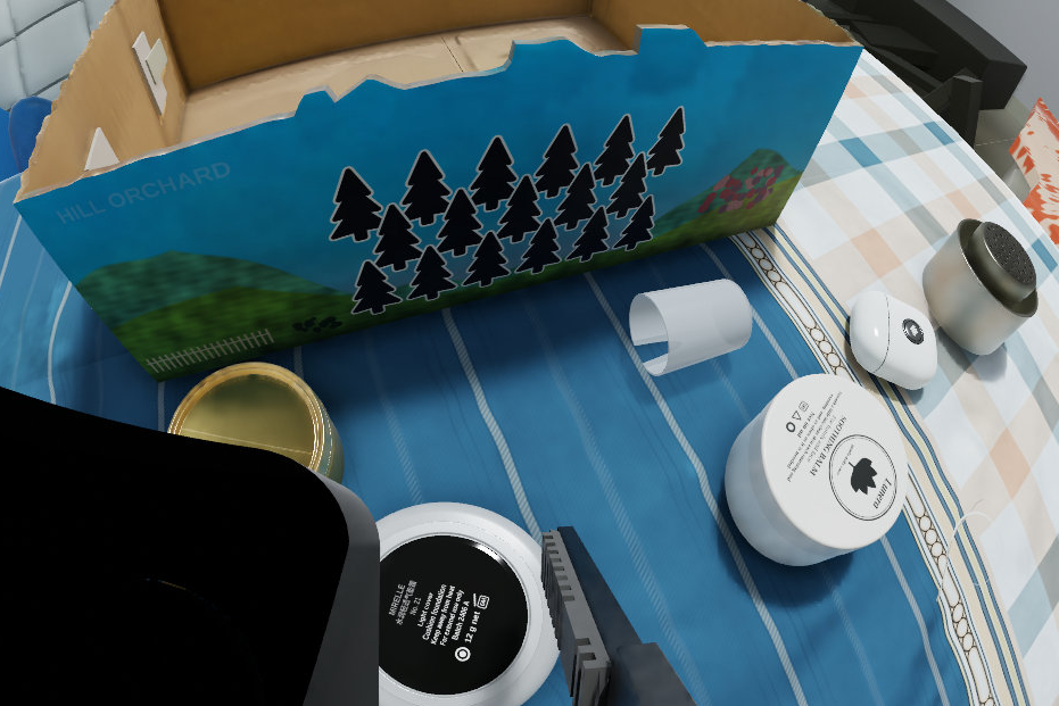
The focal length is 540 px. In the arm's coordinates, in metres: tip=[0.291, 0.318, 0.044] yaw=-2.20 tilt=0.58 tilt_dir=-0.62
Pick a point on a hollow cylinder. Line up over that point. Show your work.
Hollow cylinder: pixel (703, 329)
Spot straight below the gripper: (424, 573)
Gap right in the image ≈ 0.105 m
Gap up in the image ≈ 0.087 m
Image right, in the arm's axes = (cos(yaw), sin(yaw)) = (cos(-2.20), sin(-2.20)) = (-0.589, -0.808)
Image up, in the arm's axes = (-sin(yaw), cos(yaw)) = (0.808, -0.589)
Move = gap right * image right + gap up * image up = 0.105 * (-0.589, -0.808) + 0.087 * (0.808, -0.589) = (0.008, -0.136) m
Target = tip + move = (0.291, 0.318) + (0.008, -0.136) = (0.299, 0.182) m
Length of the move = sqrt(0.008^2 + (-0.136)^2) = 0.136 m
Lined up already (within 0.02 m)? 0.136 >= 0.02, so no
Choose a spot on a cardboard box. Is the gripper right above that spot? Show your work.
Cardboard box: pixel (174, 187)
Spot straight below the gripper: (424, 573)
Gap right in the image ≈ -0.074 m
Gap up in the image ≈ 0.092 m
Image right, in the arm's axes = (cos(yaw), sin(yaw)) = (cos(-2.20), sin(-2.20)) = (-0.589, -0.808)
Image up, in the arm's axes = (-sin(yaw), cos(yaw)) = (0.808, -0.589)
Move = gap right * image right + gap up * image up = -0.074 * (-0.589, -0.808) + 0.092 * (0.808, -0.589) = (0.118, 0.006) m
Target = tip + move = (0.291, 0.318) + (0.118, 0.006) = (0.409, 0.324) m
Length of the move = sqrt(0.118^2 + 0.006^2) = 0.118 m
Lined up (within 0.02 m)? 0.118 >= 0.02, so no
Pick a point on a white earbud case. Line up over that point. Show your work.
White earbud case: pixel (907, 349)
Spot straight below the gripper: (424, 573)
Gap right in the image ≈ 0.223 m
Gap up in the image ≈ 0.078 m
Image right, in the arm's axes = (cos(yaw), sin(yaw)) = (cos(-2.20), sin(-2.20)) = (-0.589, -0.808)
Image up, in the arm's axes = (-sin(yaw), cos(yaw)) = (0.808, -0.589)
Move = gap right * image right + gap up * image up = 0.223 * (-0.589, -0.808) + 0.078 * (0.808, -0.589) = (-0.068, -0.226) m
Target = tip + move = (0.291, 0.318) + (-0.068, -0.226) = (0.223, 0.092) m
Length of the move = sqrt((-0.068)^2 + (-0.226)^2) = 0.236 m
Lined up already (within 0.02 m)? 0.236 >= 0.02, so no
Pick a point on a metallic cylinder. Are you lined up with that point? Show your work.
Metallic cylinder: pixel (943, 296)
Spot straight below the gripper: (424, 573)
Gap right in the image ≈ 0.281 m
Gap up in the image ≈ 0.115 m
Image right, in the arm's axes = (cos(yaw), sin(yaw)) = (cos(-2.20), sin(-2.20)) = (-0.589, -0.808)
Image up, in the arm's axes = (-sin(yaw), cos(yaw)) = (0.808, -0.589)
Move = gap right * image right + gap up * image up = 0.281 * (-0.589, -0.808) + 0.115 * (0.808, -0.589) = (-0.073, -0.295) m
Target = tip + move = (0.291, 0.318) + (-0.073, -0.295) = (0.218, 0.023) m
Length of the move = sqrt((-0.073)^2 + (-0.295)^2) = 0.304 m
Lined up (within 0.02 m)? 0.304 >= 0.02, so no
